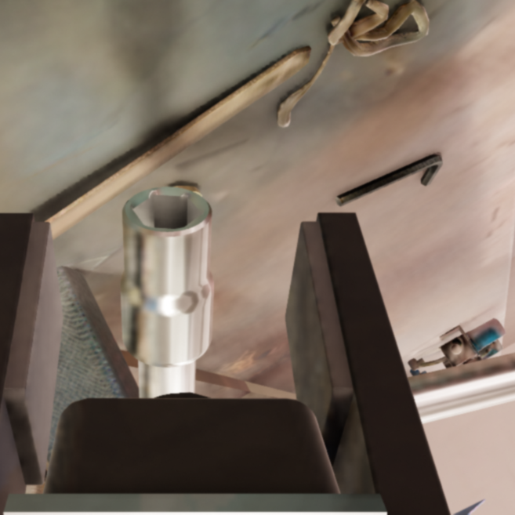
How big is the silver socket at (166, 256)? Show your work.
Real size ≈ 4.2 cm
Opposite edges: (166, 186), (166, 367)
Size in the image = 367 - 186 = 181 px
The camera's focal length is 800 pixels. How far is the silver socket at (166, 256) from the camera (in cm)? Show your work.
Depth = focal length · real size / size in the image = 800 · 4.2 / 181 = 18.6 cm
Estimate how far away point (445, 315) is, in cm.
104.0
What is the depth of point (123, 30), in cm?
25.9
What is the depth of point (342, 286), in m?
0.126
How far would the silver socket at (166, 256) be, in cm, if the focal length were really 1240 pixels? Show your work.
Depth = focal length · real size / size in the image = 1240 · 4.2 / 181 = 28.8 cm
